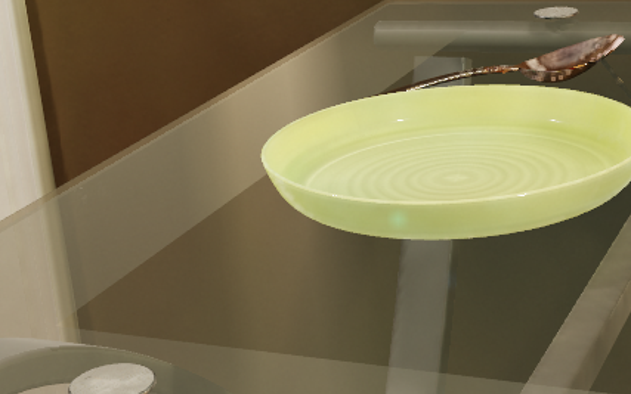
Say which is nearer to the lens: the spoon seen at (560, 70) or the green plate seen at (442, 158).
green plate
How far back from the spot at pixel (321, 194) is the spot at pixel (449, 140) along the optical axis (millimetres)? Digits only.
125
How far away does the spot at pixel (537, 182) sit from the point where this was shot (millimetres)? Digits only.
680
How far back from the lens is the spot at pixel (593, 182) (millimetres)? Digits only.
619
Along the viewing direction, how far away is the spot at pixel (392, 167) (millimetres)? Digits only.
722
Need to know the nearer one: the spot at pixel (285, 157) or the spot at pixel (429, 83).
spot at pixel (285, 157)
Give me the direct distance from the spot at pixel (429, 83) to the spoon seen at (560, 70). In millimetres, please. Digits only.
90
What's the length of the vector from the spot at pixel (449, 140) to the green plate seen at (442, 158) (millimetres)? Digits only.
30
